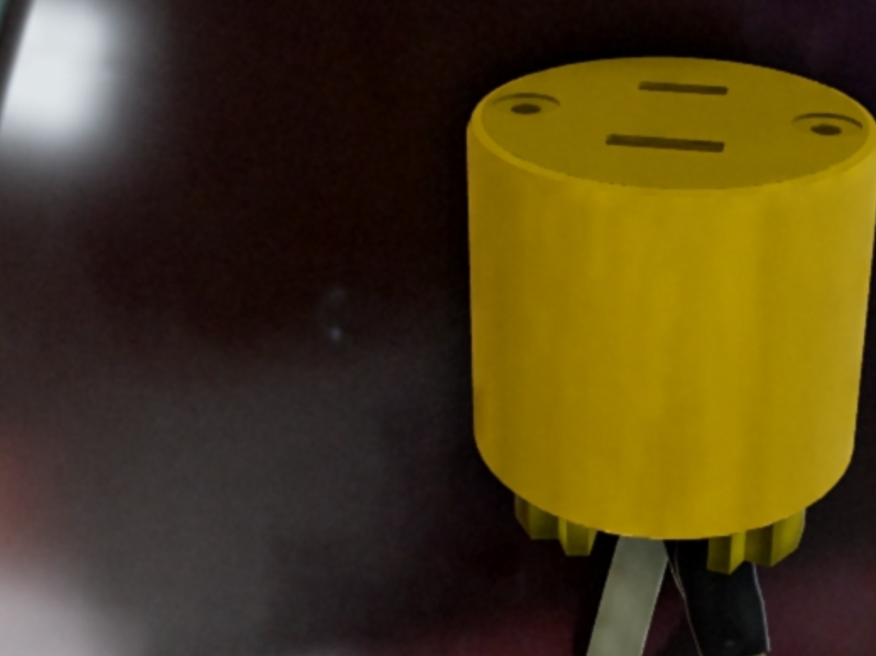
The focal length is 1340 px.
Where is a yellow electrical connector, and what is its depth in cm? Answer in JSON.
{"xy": [695, 381], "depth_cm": 9.2}
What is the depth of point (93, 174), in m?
0.11
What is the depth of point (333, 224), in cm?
11.7
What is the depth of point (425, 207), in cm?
11.8
